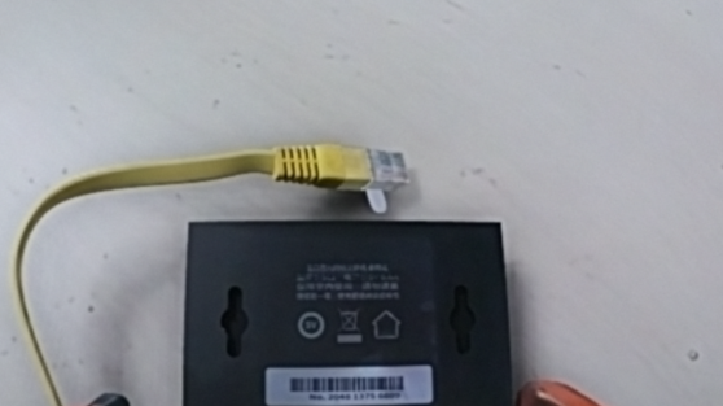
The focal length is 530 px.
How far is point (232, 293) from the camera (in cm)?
13.2
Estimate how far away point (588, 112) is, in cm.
17.0
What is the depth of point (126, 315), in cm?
14.9
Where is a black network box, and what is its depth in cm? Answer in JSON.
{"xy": [442, 323], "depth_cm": 12.9}
